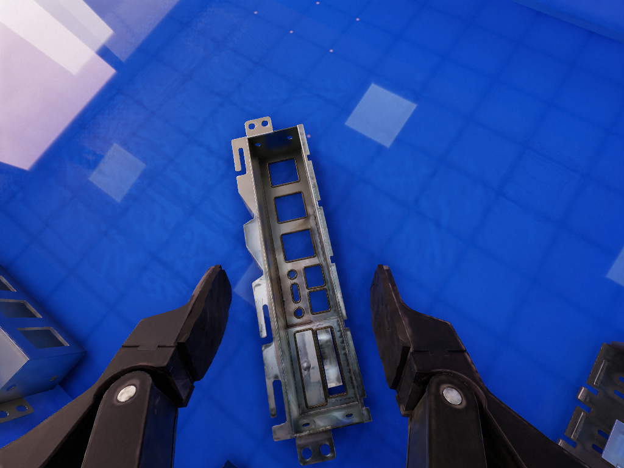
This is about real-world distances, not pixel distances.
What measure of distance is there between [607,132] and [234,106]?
202mm

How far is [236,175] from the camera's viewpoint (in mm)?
139

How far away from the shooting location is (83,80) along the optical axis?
16.3 centimetres

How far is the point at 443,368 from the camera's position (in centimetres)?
6.1

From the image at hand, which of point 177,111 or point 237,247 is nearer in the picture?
point 237,247

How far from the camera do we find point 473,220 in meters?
0.125

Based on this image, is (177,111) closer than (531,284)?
No

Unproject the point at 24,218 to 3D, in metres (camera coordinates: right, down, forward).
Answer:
(-0.158, -0.009, 0.140)

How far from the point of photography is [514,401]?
4.11 inches

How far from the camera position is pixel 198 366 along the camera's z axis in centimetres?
7.5

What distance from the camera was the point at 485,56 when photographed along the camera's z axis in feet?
0.488

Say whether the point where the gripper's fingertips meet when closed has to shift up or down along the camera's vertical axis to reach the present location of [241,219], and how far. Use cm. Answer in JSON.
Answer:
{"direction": "up", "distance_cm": 2.4}

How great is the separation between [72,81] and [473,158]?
0.811ft

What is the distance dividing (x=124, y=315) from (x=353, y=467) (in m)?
0.122

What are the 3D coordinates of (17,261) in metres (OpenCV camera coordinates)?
(-0.155, 0.014, 0.134)

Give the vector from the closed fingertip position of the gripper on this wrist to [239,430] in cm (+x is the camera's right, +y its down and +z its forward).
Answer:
(-2.6, 6.7, 0.1)

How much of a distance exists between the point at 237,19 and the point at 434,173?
16.2 centimetres

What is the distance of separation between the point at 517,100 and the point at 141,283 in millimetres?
221

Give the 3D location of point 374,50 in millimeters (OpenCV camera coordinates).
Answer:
(38, -112, 155)

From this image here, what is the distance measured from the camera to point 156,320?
0.242ft

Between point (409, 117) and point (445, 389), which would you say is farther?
point (409, 117)

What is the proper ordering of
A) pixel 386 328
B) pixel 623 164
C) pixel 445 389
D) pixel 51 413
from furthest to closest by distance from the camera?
pixel 623 164
pixel 51 413
pixel 386 328
pixel 445 389

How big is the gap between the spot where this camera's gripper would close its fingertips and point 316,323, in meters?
0.026

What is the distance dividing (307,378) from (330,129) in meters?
0.126

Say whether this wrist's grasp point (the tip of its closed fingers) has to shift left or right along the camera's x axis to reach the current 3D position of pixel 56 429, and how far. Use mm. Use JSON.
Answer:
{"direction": "left", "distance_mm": 46}

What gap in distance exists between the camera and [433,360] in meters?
0.063

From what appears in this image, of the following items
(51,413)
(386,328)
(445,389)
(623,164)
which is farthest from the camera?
(623,164)
